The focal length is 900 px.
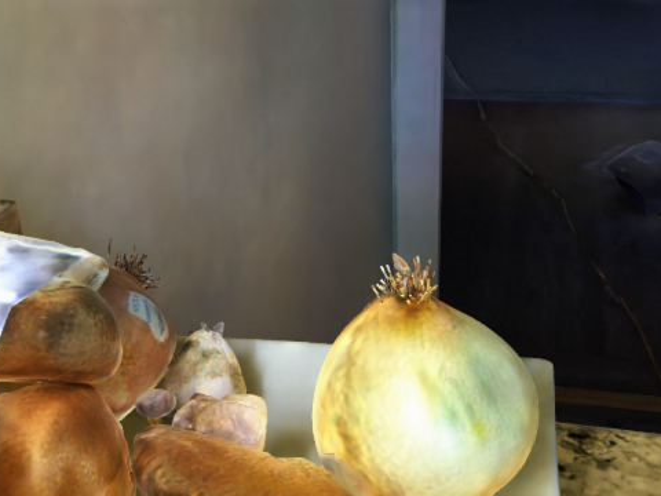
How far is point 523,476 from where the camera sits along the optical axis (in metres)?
0.369

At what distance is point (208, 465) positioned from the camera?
1.059ft

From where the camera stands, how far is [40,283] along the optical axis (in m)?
0.306

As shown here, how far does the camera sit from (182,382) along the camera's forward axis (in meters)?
0.404

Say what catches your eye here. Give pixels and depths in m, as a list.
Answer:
- garlic bulb (230,414): 0.364 m
- onion (463,385): 0.317 m

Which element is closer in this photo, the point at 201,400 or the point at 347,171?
the point at 201,400

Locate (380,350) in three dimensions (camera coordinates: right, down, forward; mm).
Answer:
(18, 37, 325)

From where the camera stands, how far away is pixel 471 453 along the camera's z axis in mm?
314

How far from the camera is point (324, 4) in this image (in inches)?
45.54

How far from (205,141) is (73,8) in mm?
243

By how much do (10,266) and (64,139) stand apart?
256 millimetres

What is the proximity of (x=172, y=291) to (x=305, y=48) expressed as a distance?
457mm

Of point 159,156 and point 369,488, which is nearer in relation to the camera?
point 369,488

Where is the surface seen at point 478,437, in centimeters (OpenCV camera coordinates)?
(5.1, 6.6, 31.4)

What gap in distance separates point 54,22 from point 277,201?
0.497 m

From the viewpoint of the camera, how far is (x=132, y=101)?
2.079 feet

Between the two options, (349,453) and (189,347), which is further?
(189,347)

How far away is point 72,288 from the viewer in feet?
1.096
